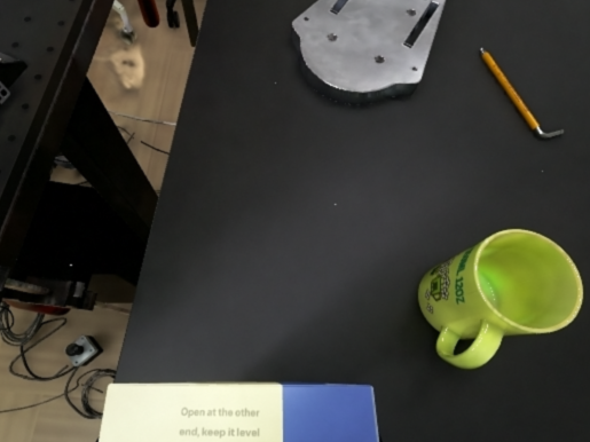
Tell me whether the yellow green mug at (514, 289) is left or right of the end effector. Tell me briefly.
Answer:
Right, no doubt.
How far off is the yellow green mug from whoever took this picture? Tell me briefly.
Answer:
Estimated at 12.2 inches.
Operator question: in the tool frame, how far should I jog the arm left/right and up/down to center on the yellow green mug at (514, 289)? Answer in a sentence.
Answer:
You'd move 10.1 inches to the right and 1.7 inches down.
